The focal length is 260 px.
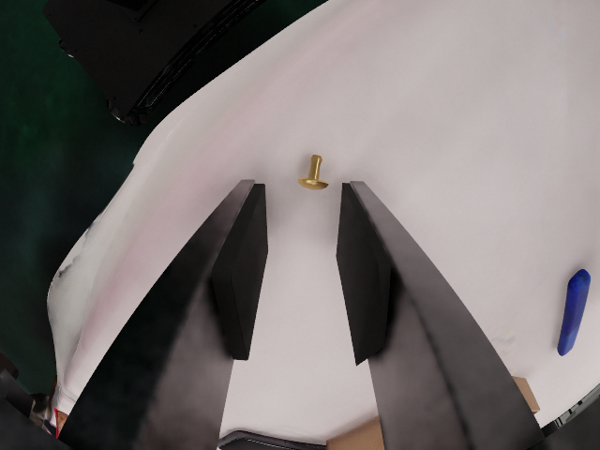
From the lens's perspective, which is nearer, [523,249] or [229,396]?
[523,249]

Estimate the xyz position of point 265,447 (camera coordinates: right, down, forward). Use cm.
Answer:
(-3.1, 20.2, 17.7)

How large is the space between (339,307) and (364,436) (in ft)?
0.473

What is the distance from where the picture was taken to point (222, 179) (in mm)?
77

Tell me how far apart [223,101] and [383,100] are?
2.81 inches

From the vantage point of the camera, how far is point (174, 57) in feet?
1.485

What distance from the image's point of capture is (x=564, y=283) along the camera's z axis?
101 millimetres

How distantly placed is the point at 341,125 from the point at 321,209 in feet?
0.087

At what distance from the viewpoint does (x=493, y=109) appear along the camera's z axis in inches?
2.51

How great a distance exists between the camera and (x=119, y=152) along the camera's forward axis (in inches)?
31.63

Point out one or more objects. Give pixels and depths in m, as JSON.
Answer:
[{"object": "blue bar", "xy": [571, 325], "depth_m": 0.104}, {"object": "small gold rivet", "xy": [310, 185], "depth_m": 0.069}]

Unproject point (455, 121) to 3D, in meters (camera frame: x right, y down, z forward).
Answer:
(0.048, -0.032, 0.067)

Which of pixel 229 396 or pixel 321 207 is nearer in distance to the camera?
pixel 321 207

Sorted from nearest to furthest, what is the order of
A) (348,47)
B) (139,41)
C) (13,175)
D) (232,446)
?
1. (348,47)
2. (232,446)
3. (139,41)
4. (13,175)

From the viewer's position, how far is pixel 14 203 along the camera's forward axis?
0.889 metres

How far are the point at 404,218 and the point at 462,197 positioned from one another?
0.023m

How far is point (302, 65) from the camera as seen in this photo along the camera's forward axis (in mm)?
64

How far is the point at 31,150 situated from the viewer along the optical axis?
762 mm
